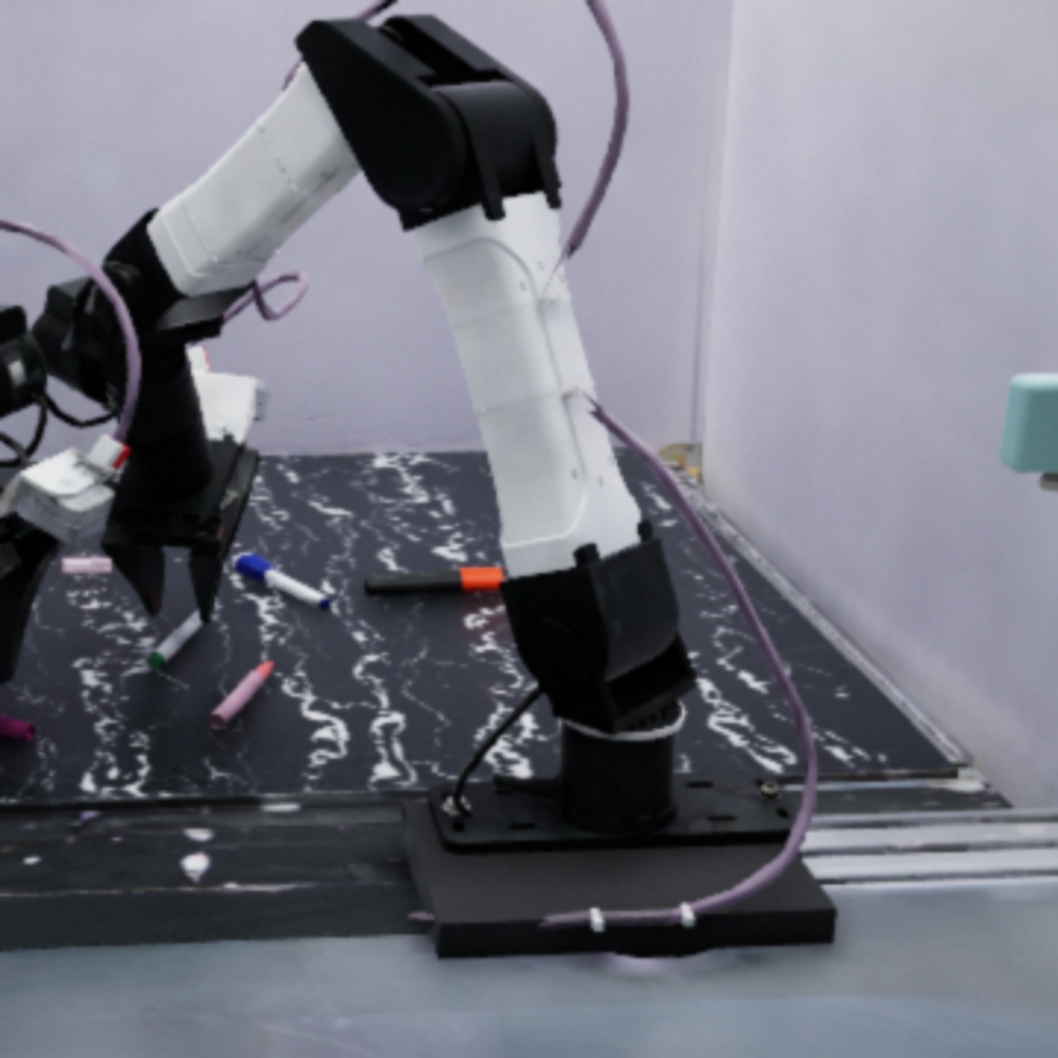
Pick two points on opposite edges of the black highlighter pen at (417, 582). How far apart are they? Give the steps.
Actual span ≈ 7.6 cm
Opposite edges: (364, 586), (463, 580)
Apparent span = √((463 - 364)² + (586 - 580)²) = 99 px
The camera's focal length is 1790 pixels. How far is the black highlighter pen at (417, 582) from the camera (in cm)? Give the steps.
Distance from the camera = focal length × actual span / apparent span = 1790 × 7.6 / 99 = 137.4 cm
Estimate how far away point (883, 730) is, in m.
1.15
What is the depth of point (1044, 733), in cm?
111.9
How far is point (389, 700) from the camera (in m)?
1.19
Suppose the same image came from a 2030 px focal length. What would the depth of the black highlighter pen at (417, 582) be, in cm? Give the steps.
Distance from the camera = focal length × actual span / apparent span = 2030 × 7.6 / 99 = 155.8 cm
